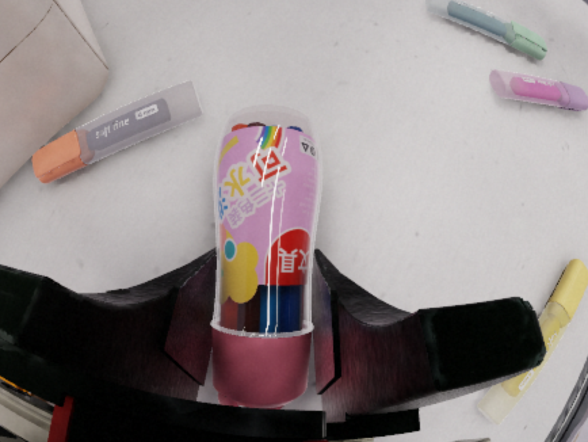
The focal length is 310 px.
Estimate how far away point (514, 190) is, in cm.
15.6
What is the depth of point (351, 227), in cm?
15.7
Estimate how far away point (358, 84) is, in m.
0.179
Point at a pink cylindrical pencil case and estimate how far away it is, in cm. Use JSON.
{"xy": [249, 160], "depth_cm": 11.6}
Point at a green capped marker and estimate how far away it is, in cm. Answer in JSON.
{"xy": [492, 25], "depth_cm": 17.4}
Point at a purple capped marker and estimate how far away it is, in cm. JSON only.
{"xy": [525, 90], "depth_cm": 15.6}
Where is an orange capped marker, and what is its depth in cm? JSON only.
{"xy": [167, 101], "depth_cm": 16.2}
